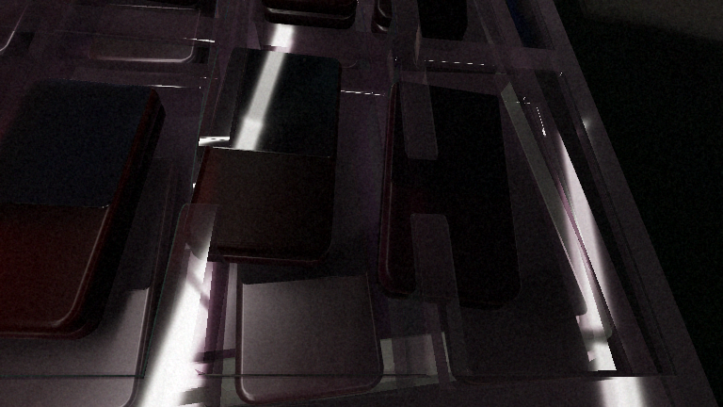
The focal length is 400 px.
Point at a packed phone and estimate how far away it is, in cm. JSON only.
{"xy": [474, 202], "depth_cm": 16.3}
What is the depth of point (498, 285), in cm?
14.6
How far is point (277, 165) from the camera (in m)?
0.160
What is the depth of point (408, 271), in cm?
14.5
